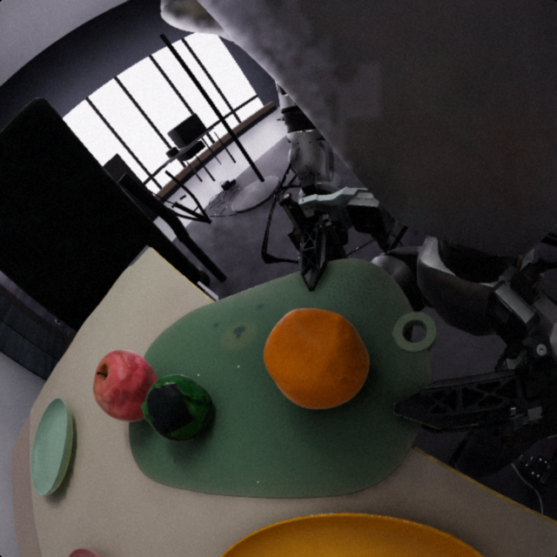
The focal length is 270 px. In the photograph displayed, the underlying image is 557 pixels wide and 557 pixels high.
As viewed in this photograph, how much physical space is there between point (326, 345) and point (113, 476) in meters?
0.30

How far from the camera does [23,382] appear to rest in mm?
665

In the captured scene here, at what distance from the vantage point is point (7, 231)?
0.44 meters

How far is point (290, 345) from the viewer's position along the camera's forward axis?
15.1 cm

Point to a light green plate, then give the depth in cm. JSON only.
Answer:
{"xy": [54, 437], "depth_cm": 30.8}

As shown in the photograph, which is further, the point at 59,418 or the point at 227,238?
the point at 227,238

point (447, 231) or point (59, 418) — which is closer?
point (447, 231)

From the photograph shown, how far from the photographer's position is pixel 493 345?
2.423 ft

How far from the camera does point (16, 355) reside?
2.401 feet

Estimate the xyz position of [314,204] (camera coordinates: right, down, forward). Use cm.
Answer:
(4.0, -8.3, 29.2)

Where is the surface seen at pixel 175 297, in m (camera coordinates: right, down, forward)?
(-0.151, 0.027, 0.375)

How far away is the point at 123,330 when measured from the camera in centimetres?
40.0

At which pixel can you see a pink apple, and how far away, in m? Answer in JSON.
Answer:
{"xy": [123, 370], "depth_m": 0.216}

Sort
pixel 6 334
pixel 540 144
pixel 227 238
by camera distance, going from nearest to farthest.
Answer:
pixel 540 144 < pixel 6 334 < pixel 227 238

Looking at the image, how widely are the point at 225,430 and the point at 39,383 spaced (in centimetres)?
115.6

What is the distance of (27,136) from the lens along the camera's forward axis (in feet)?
1.31

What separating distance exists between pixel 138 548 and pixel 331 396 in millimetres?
259

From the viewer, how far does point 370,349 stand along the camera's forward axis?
185mm

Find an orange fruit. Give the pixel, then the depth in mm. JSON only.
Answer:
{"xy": [325, 372], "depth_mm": 136}

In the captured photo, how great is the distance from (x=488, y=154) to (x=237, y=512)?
0.27 m
